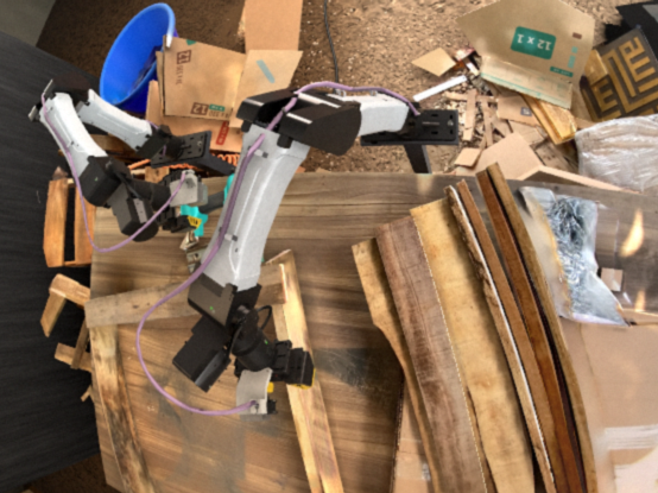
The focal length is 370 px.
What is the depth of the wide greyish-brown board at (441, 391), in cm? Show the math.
True span ≈ 6.7 cm
Edges: (422, 396), (461, 386)
Span in pixels = √((461 - 422)² + (396 - 386)²) = 40 px
Depth = focal length · true span / span in pixels = 370 · 6.7 / 40 = 62.0 cm
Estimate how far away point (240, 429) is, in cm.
84.2
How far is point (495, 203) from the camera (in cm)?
58.6
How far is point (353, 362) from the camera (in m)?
0.772
